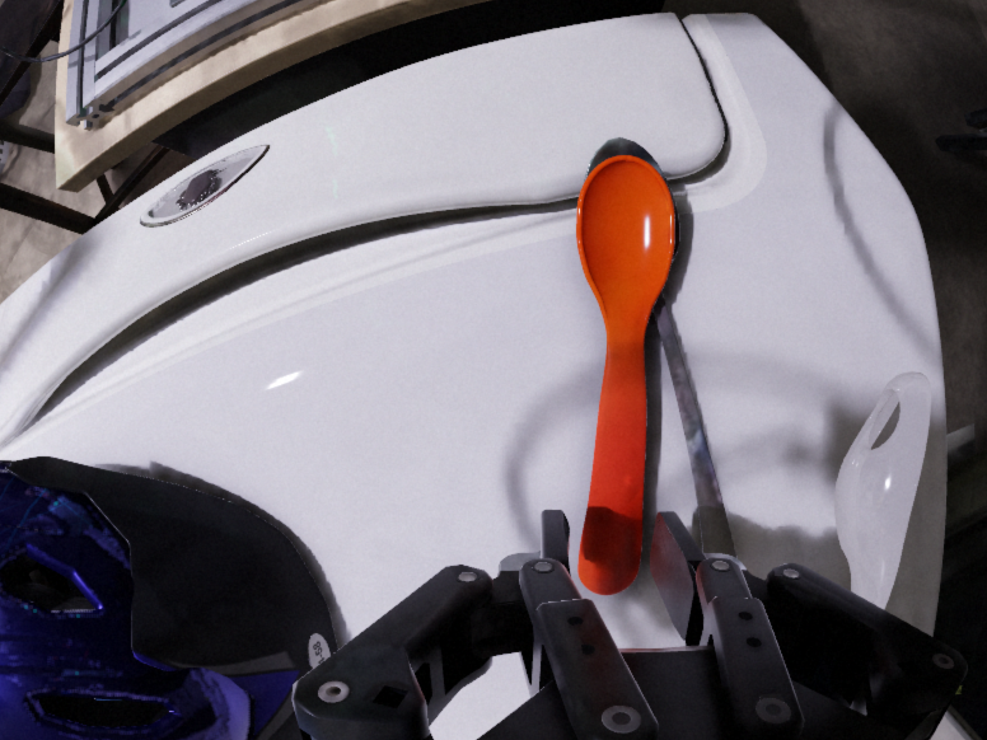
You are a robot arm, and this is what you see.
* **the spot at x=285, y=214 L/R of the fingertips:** left
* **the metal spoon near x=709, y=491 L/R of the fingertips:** right
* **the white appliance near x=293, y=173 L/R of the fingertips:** left
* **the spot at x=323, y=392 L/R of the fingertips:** left
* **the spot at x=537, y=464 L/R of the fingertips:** left
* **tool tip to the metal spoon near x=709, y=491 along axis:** 2.4 centimetres
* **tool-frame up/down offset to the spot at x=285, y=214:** 12.1 centimetres up
